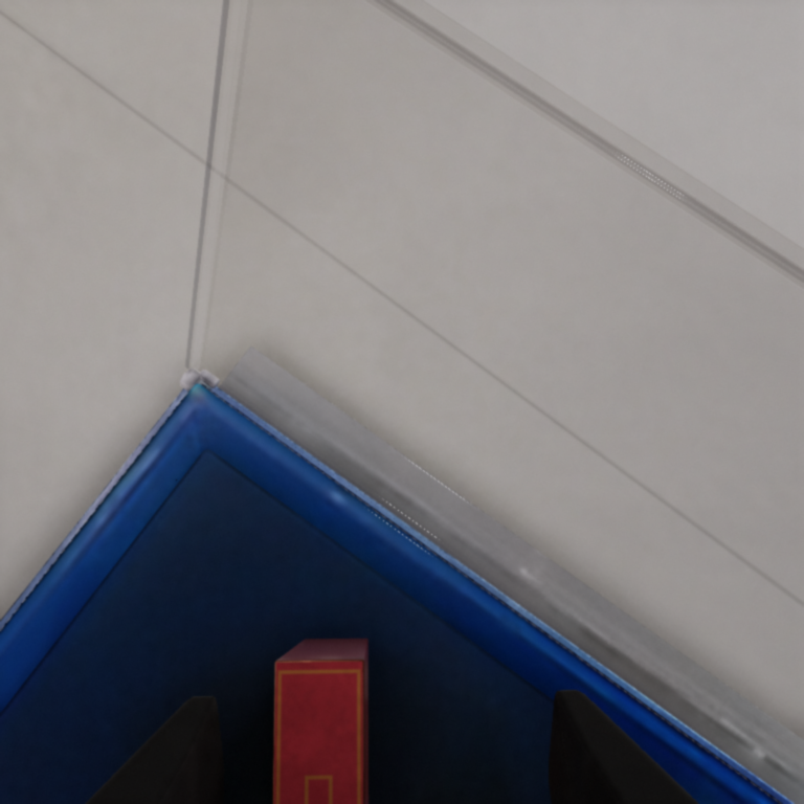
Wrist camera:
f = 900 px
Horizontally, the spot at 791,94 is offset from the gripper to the right.
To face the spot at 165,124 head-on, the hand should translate 2 inches left and 2 inches up.
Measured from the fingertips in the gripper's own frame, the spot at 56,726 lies 2 inches left, 1 inch down and 1 inch forward.
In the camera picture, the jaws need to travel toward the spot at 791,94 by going up.
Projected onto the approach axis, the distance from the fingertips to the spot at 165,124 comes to 4 inches.
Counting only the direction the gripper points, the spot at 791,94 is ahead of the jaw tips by 4 inches.
